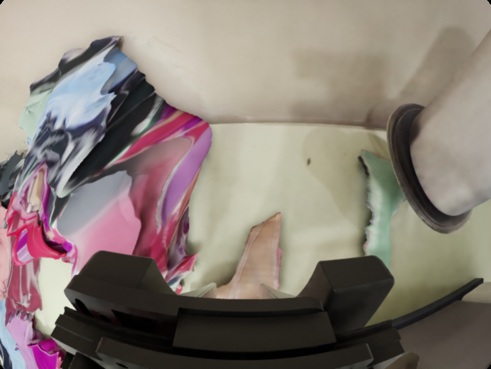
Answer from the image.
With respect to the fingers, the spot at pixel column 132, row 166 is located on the left.
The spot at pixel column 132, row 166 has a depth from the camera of 148mm.
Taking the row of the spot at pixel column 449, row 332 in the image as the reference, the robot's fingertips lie above it.
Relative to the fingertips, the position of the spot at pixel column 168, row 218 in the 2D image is higher.
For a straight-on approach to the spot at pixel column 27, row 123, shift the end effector 225mm to the left and 138mm up.
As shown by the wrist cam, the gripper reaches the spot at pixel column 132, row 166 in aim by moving up.
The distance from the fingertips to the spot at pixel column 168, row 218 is 78mm.
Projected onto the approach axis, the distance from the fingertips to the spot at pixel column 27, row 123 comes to 42mm.
